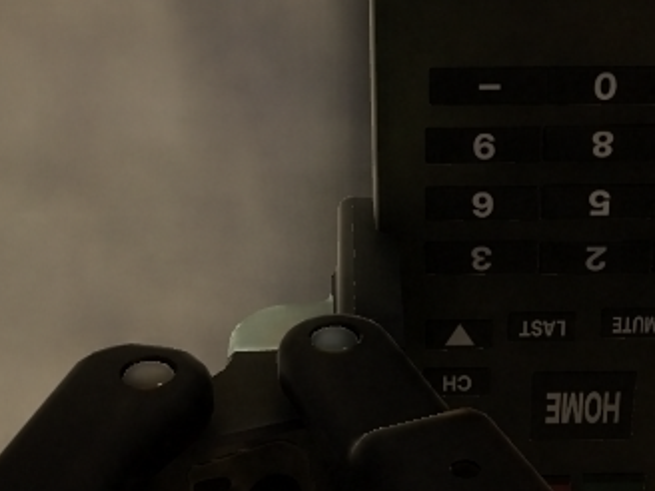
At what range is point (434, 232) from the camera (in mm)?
149

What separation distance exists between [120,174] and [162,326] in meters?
0.026

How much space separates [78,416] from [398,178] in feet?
0.175

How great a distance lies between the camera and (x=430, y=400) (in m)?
0.111

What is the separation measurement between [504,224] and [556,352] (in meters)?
0.020

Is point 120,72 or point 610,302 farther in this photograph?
point 120,72

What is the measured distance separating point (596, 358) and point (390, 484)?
0.069 meters

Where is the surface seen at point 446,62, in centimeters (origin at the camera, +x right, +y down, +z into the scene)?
(1.4, -2.1, 14.0)

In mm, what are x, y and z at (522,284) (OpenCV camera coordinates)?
(25, 5, 152)

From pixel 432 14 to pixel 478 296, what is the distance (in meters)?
0.037

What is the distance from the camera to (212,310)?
0.190 metres

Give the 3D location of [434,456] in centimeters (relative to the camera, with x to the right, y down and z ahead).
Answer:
(0.9, 1.7, 9.6)

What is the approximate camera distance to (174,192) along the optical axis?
0.595 ft

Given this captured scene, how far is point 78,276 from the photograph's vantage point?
0.615 ft

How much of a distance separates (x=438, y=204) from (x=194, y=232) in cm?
5.0

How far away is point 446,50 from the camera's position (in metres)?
0.140

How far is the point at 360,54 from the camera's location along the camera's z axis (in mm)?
172

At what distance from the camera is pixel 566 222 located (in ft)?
0.488

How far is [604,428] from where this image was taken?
161mm
